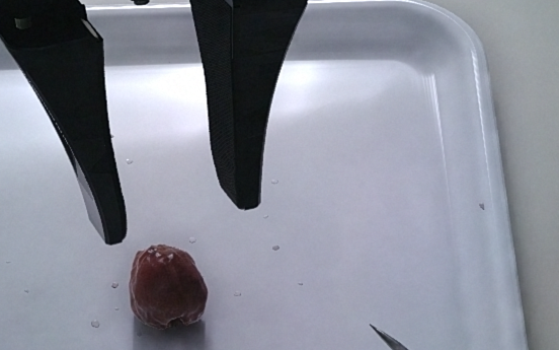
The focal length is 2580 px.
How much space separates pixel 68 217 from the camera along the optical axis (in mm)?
816

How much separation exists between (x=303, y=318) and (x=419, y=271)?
41 mm

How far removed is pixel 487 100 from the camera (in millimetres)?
840

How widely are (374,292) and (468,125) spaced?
0.073 m

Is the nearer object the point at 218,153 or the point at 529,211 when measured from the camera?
the point at 218,153

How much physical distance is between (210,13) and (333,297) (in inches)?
4.43

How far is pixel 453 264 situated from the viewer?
0.805 meters

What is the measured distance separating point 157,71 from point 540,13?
134 millimetres

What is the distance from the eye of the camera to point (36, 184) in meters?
0.826

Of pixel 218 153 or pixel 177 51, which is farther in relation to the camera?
pixel 177 51

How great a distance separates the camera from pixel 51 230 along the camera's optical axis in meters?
0.812

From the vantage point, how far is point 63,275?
2.625 feet

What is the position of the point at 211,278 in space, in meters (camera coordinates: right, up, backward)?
(-0.021, -0.032, -0.800)

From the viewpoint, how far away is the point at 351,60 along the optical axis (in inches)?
34.07

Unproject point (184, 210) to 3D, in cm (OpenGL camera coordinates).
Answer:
(-3.0, -1.1, -81.8)

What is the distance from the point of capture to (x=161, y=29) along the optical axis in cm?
86.7

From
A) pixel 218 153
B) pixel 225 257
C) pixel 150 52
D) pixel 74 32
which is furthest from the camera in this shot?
pixel 150 52

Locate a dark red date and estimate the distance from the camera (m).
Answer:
(156, 297), 0.767 m
